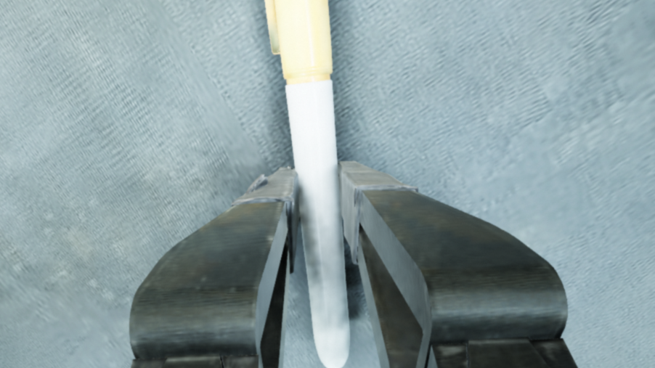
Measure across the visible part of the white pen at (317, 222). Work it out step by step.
True size ≈ 1.1 cm
Endpoints: (301, 223), (341, 221)
Apparent size = √((341 - 301)² + (223 - 221)²) = 40 px
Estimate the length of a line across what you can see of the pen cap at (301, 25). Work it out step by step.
True size ≈ 1.6 cm
Endpoints: (268, 28), (329, 23)
Apparent size = √((329 - 268)² + (28 - 23)²) = 61 px
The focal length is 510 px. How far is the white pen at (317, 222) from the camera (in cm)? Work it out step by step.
Distance from the camera = focal length · true size / apparent size = 510 · 1.1 / 40 = 14.0 cm
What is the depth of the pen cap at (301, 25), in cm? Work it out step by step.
Distance from the camera = focal length · true size / apparent size = 510 · 1.6 / 61 = 13.4 cm
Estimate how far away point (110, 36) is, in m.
0.145
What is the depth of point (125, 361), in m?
0.181
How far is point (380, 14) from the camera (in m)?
0.142
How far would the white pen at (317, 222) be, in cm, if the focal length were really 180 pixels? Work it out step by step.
Distance from the camera = focal length · true size / apparent size = 180 · 1.1 / 40 = 5.0 cm
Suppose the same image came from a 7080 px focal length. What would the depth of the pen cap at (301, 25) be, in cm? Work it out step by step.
Distance from the camera = focal length · true size / apparent size = 7080 · 1.6 / 61 = 185.7 cm
